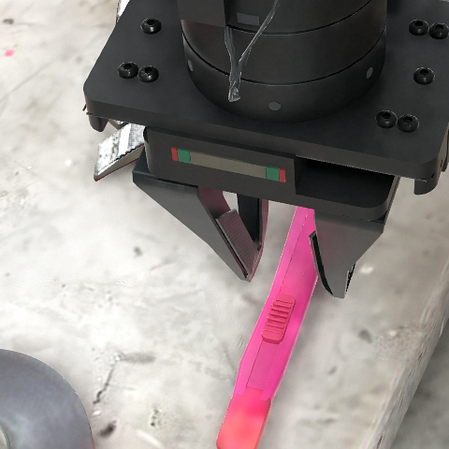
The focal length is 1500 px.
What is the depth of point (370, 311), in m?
0.524
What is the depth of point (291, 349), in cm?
50.9
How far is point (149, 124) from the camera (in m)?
0.416
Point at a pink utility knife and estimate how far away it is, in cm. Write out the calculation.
Location: (259, 386)
Endpoints: (255, 325), (296, 340)
Size in pixels = sqrt((296 - 255)**2 + (340 - 325)**2) = 44 px
Physical size ~ 1.5 cm
Distance from the camera = focal length * physical size / size in pixels = 1500 * 1.5 / 44 = 51.1 cm
